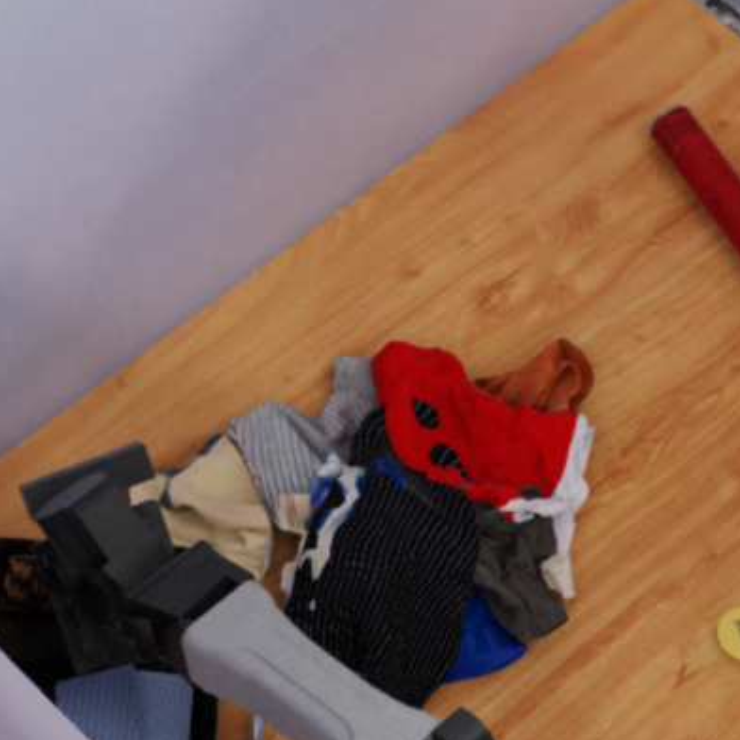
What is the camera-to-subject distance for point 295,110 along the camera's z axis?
94.78 inches

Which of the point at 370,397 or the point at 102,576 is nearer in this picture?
the point at 102,576

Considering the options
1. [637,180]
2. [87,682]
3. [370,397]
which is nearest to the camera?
[87,682]

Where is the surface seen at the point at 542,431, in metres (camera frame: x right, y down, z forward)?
(0.136, 0.048, 2.395)

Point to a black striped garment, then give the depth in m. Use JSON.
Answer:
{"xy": [397, 639], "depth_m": 2.293}

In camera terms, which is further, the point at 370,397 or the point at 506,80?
the point at 506,80

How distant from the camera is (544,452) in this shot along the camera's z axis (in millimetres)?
2395

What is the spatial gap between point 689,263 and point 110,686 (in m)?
0.63

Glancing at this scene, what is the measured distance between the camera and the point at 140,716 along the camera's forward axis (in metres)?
2.26

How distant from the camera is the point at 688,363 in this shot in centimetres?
249.9

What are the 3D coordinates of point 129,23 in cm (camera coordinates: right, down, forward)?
(-16.9, -24.3, 214.2)

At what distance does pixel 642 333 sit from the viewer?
2.51 meters

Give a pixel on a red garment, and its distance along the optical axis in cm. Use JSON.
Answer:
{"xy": [503, 437], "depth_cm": 240.2}

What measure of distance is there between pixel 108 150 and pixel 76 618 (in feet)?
1.15

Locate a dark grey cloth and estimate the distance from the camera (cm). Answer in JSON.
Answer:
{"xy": [527, 597], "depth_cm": 231.3}

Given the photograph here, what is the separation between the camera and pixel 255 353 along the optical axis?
2.48m

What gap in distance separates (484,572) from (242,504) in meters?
0.20

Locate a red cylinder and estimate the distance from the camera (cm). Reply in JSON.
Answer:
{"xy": [701, 155], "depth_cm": 257.0}

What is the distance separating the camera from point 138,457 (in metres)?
2.11

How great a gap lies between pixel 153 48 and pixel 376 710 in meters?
0.56

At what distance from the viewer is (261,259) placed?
2535 mm
